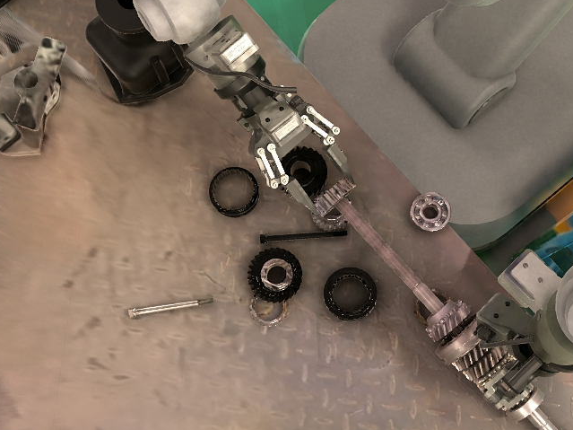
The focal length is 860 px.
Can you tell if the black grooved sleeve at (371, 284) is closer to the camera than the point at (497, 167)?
yes

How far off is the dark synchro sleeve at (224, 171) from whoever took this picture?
about 1.145 metres

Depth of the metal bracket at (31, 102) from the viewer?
about 1.156 metres

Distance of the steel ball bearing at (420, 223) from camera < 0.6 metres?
no

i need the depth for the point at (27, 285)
about 1.148 metres

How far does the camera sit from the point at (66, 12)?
about 1.246 metres

